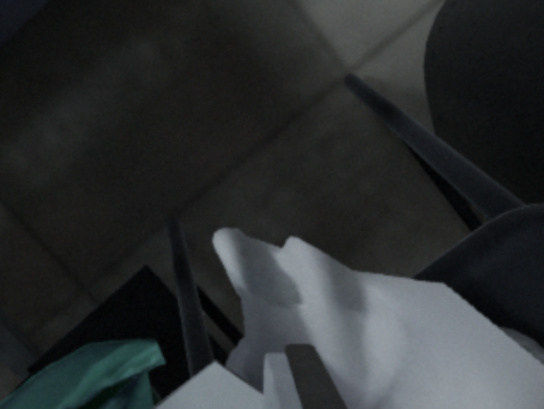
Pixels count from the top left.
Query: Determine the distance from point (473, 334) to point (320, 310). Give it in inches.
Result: 2.6 inches
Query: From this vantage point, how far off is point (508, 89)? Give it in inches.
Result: 22.6 inches
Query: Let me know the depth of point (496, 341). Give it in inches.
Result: 12.1 inches
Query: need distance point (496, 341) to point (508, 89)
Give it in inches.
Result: 12.6 inches
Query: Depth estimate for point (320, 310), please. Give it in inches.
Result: 11.7 inches
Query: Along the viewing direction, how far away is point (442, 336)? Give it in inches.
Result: 12.0 inches
